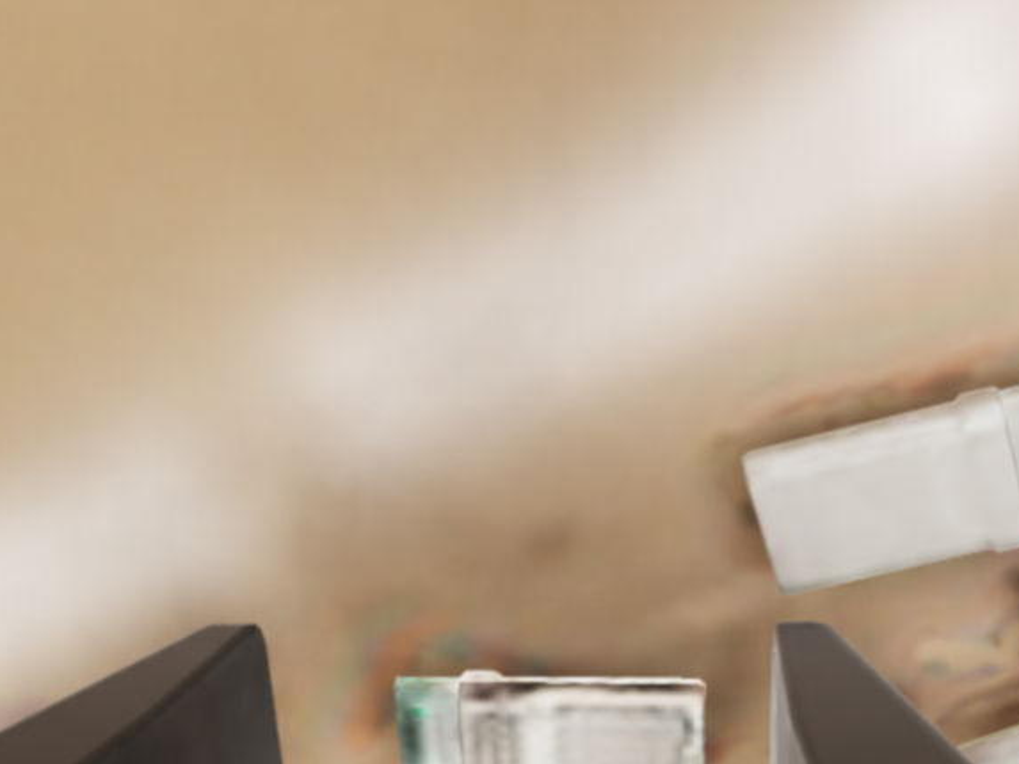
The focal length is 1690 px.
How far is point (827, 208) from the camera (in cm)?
8.2
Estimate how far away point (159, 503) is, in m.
0.09
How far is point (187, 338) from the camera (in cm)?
8.5
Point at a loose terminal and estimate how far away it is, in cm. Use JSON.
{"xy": [523, 720], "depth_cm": 9.0}
